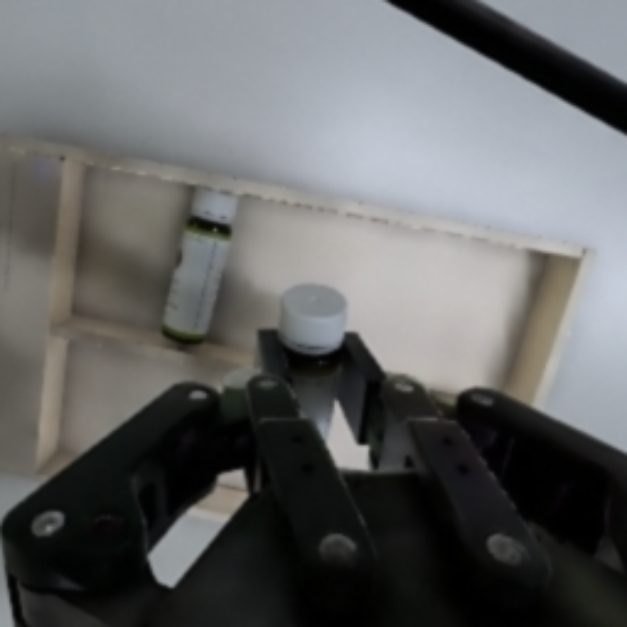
Between the point at [345, 190] and the white bottle near [202, 244], what's the distance?
=> Roughly 8.0 centimeters in a straight line.
How far into the scene is the point at [217, 84], counting from the camera?
=> Estimated at 24.2 centimeters.
Distance from camera: which is greater, the white bottle near [202, 244] or the point at [500, 350]?
=> The point at [500, 350], I'd say.
Verify: the point at [527, 308] has smaller depth from the camera than the point at [72, 82]. Answer yes or no.
=> No
Along the viewing direction, how far away is the point at [57, 1]?
=> Roughly 22.7 centimeters.
quick q: the point at [345, 190] under 60 centimeters from the cam? Answer yes or no.
=> Yes
